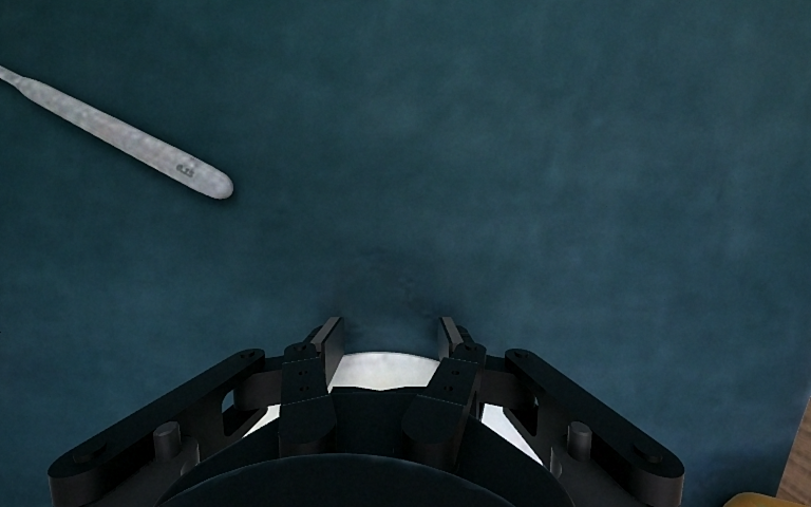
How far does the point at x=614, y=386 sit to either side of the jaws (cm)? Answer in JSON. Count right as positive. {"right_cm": 13.3}
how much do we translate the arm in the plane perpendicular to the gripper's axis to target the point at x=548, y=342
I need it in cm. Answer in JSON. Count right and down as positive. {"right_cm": 9.3, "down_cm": 0.8}
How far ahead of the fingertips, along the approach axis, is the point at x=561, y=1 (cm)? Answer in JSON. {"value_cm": 1.0}
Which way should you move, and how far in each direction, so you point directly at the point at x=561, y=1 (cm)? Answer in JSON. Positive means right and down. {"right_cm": 8.9, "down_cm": -17.7}
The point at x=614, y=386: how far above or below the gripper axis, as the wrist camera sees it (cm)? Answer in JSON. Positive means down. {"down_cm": 3.5}
